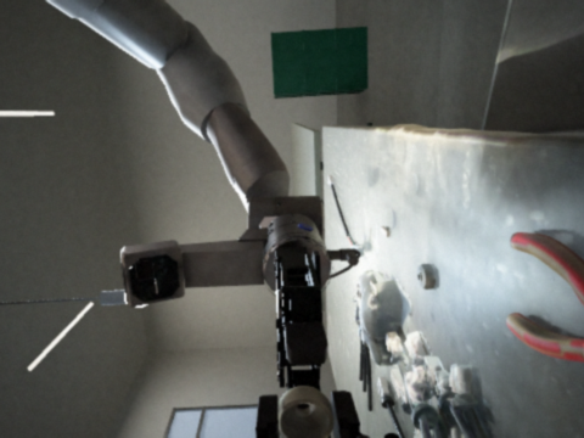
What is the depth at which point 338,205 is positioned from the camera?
40.49 inches

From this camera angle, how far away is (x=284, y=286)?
0.19 metres

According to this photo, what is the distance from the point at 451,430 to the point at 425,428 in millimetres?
25

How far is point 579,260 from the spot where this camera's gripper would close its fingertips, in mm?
169

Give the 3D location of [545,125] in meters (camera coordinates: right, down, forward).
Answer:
(0.715, -0.263, 1.115)

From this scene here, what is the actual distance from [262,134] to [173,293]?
0.23m

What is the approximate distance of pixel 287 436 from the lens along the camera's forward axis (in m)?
0.16

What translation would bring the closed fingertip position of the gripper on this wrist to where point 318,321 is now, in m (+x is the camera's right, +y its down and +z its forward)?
(0.007, -0.032, 0.017)

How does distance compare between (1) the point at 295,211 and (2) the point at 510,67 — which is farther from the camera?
(2) the point at 510,67

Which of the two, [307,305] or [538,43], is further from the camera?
[538,43]

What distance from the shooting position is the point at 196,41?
513 millimetres

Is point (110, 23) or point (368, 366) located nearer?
point (110, 23)

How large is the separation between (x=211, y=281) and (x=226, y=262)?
0.02m

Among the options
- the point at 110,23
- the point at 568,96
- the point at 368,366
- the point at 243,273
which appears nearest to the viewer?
the point at 243,273

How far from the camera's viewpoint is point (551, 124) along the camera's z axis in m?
1.11

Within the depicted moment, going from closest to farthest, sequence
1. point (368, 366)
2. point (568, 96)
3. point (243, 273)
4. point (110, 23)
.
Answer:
1. point (243, 273)
2. point (110, 23)
3. point (368, 366)
4. point (568, 96)

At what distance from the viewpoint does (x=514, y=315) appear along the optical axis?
0.27 meters

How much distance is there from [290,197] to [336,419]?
28.4 cm

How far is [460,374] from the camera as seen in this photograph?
35.9 centimetres

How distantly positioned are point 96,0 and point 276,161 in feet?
0.84

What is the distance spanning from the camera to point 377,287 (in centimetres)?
57.8

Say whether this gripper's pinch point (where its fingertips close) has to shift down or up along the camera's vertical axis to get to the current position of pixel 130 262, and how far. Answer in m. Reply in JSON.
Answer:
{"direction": "up", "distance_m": 0.048}

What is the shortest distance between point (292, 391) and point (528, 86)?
3.862ft

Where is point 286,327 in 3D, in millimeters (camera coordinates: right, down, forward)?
(-3, 50, 172)

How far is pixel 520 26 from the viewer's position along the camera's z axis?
3.211ft

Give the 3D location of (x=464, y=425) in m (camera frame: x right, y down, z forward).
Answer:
(0.151, 0.182, 0.343)

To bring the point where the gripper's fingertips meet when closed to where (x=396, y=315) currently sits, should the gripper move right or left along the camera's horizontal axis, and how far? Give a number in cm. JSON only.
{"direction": "right", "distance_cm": 14.4}
